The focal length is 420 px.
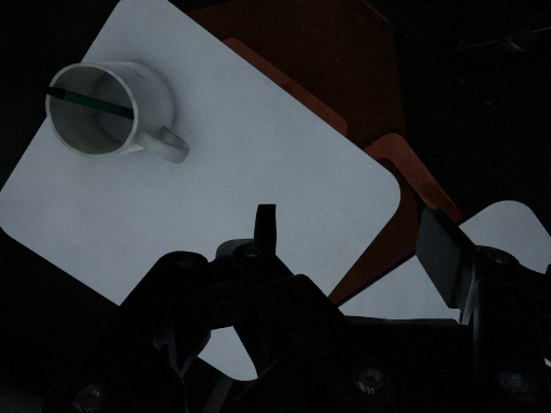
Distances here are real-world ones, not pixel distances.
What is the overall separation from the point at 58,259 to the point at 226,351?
0.25 m

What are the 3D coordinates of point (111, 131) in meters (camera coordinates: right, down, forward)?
(-0.194, -0.088, 0.496)

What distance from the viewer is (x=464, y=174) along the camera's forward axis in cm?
113.3

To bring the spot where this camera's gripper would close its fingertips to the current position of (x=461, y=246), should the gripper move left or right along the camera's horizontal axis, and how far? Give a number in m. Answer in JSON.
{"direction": "right", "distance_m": 0.031}

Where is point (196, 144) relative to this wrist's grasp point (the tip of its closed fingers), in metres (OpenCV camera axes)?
(-0.123, -0.081, 0.329)

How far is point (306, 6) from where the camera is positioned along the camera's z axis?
1.03 metres

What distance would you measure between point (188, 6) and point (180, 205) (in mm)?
721

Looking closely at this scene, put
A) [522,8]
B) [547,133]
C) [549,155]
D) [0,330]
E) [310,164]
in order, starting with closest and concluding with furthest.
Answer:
[522,8] → [310,164] → [547,133] → [549,155] → [0,330]

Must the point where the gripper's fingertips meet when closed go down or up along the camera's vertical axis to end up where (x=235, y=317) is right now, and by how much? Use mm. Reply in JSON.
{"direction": "down", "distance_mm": 26}

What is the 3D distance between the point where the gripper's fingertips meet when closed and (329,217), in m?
0.35

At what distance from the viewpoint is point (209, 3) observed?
3.402ft

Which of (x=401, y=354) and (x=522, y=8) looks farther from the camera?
(x=522, y=8)

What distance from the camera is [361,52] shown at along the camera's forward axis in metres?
1.06

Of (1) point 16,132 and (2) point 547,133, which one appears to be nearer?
(2) point 547,133

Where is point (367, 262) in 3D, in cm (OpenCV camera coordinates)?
(26.5, 16.3, 121.2)

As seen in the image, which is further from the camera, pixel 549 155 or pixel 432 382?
pixel 549 155

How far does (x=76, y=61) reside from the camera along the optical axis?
1085 millimetres

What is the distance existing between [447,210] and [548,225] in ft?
1.40

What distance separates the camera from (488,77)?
3.217 ft

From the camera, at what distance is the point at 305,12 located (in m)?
1.03

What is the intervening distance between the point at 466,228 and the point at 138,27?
450 mm

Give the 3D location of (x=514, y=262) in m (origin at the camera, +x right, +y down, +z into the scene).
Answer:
(0.069, 0.016, 0.121)

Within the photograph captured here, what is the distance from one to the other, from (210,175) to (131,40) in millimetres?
175

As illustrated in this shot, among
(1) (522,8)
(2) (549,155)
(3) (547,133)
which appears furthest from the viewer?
(2) (549,155)

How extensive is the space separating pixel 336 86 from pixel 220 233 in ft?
2.25

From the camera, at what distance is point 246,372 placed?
0.59m

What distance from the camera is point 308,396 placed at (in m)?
0.08
